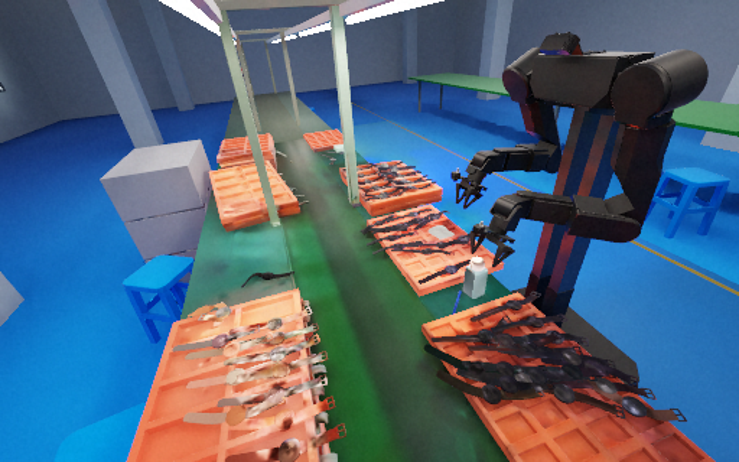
Of the white bottle at x=474, y=286 and the black watch at x=575, y=370, the more remote from the camera is the white bottle.
Of the spot at pixel x=464, y=331 and the orange tray at x=156, y=426, the more remote from the camera is the spot at pixel x=464, y=331.
Of the spot at pixel x=315, y=417 and the spot at pixel x=468, y=247, the more remote from the camera is the spot at pixel x=468, y=247.
Of the spot at pixel x=253, y=182 and the spot at pixel x=324, y=272, the more remote from the camera is the spot at pixel x=253, y=182.
Of the spot at pixel x=169, y=282 and the spot at pixel x=358, y=273, the more remote from the camera is the spot at pixel x=169, y=282.
